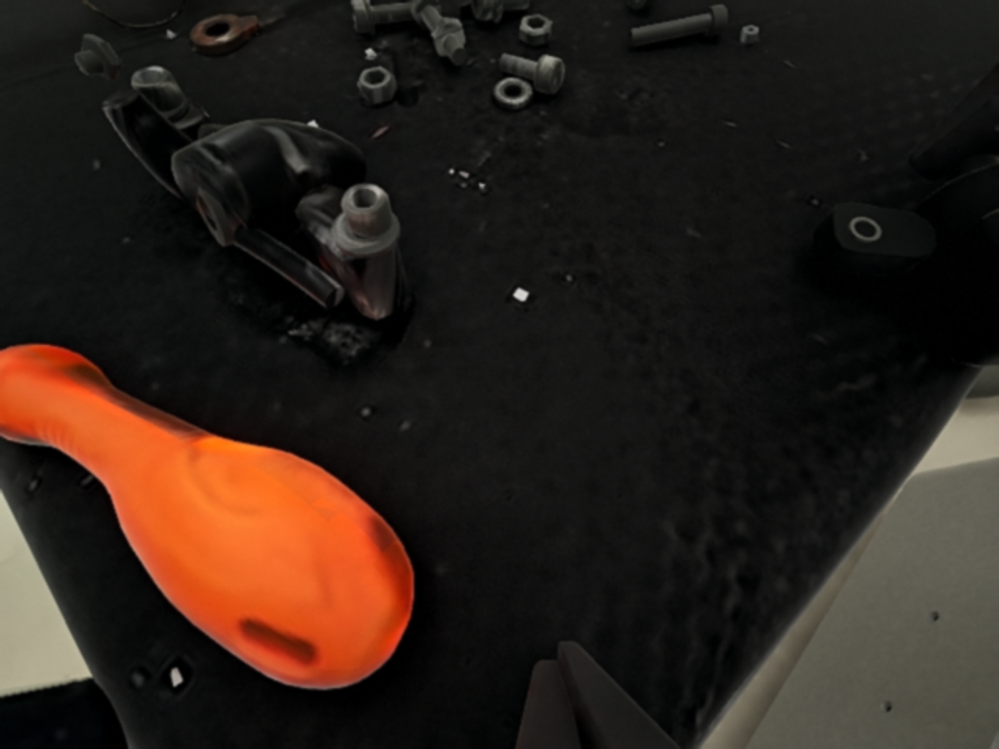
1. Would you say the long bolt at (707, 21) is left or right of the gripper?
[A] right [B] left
[A] right
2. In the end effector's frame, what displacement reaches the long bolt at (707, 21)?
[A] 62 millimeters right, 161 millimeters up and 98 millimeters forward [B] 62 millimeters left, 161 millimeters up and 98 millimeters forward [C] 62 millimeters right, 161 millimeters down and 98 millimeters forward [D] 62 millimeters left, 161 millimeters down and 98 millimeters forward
[A] 62 millimeters right, 161 millimeters up and 98 millimeters forward
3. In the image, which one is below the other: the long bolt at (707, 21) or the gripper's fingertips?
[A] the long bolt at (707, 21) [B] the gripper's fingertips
[B] the gripper's fingertips
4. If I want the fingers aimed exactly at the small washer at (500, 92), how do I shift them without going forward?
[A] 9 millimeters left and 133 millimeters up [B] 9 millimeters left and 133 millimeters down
[A] 9 millimeters left and 133 millimeters up
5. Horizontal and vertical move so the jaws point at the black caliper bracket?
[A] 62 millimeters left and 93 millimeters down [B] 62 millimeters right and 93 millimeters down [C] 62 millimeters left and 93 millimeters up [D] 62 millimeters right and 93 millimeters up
[C] 62 millimeters left and 93 millimeters up
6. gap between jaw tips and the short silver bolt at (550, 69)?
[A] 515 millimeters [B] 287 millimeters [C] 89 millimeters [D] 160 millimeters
[D] 160 millimeters
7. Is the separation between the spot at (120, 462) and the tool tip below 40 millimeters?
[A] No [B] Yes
[A] No
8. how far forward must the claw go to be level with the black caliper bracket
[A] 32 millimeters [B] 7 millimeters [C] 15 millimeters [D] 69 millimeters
[A] 32 millimeters
